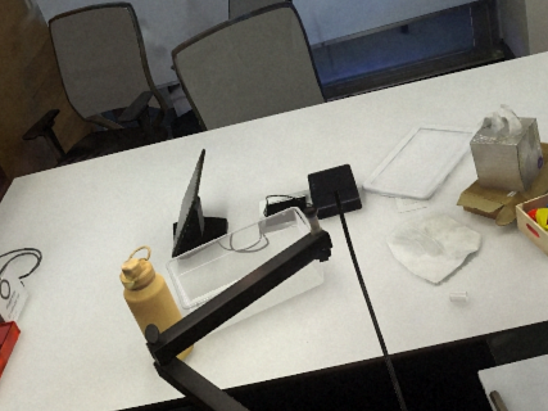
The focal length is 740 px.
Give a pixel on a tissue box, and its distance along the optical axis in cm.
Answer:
(492, 148), 164.5 cm

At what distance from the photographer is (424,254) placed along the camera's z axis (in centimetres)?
166.6

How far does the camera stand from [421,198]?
1.839 meters

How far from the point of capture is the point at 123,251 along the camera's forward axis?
6.674 ft

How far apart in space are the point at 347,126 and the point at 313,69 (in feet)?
1.403

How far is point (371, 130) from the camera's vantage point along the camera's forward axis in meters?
2.206

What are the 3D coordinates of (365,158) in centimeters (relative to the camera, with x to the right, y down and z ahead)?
(25.6, -13.2, 208.4)

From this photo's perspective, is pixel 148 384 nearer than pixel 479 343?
No

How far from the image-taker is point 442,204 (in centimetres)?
180.8

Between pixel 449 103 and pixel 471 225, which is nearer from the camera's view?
pixel 471 225

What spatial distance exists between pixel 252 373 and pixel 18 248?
3.372 feet

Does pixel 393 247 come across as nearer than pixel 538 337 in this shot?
No

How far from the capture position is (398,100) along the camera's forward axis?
231.2 centimetres

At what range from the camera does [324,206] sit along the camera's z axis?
1876mm

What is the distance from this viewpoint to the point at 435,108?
2207mm

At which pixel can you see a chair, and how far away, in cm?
[134, 116], 294.1 cm

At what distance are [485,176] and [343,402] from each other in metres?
0.992

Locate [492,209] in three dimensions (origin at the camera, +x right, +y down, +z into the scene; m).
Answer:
(0.484, 0.010, 1.654)

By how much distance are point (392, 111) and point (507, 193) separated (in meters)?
0.660
